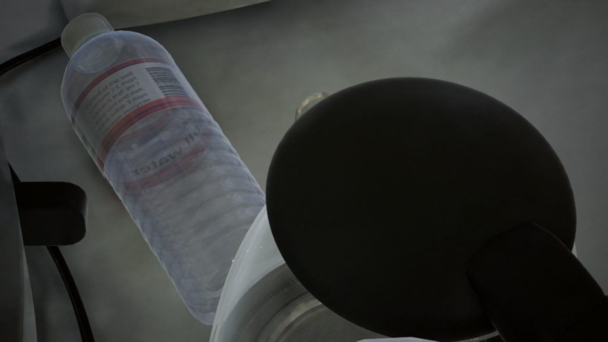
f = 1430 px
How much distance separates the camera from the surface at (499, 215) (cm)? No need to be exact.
The depth is 50 cm.

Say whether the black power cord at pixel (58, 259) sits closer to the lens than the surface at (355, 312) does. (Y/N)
N

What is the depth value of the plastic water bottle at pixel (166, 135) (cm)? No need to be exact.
71 cm.

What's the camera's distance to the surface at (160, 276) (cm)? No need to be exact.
73 cm.

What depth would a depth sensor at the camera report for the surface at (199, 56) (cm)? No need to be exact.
It's about 82 cm away.

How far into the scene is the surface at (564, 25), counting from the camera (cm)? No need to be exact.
Maybe 85 cm.

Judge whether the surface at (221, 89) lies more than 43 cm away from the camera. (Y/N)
Y

